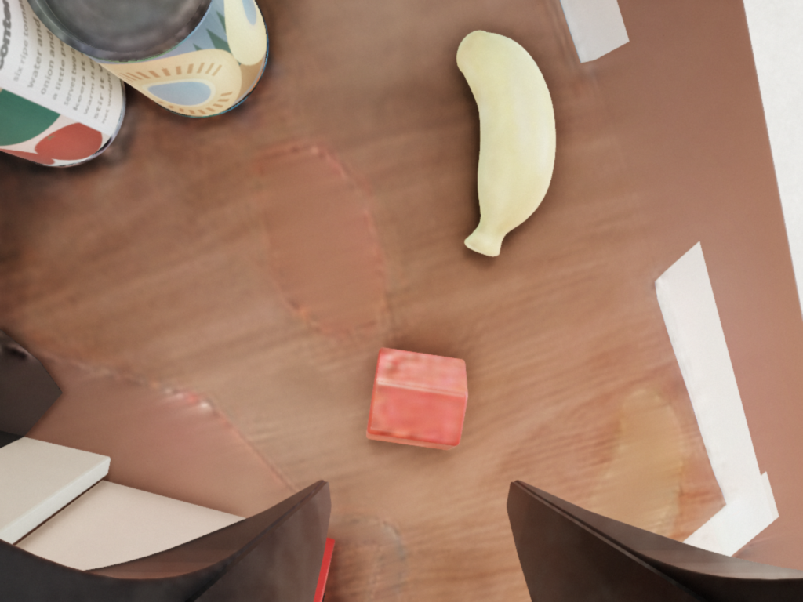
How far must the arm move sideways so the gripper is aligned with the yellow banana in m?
0.046 m right.
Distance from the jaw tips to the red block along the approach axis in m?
~0.053 m.
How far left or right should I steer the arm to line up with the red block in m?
0.003 m left.
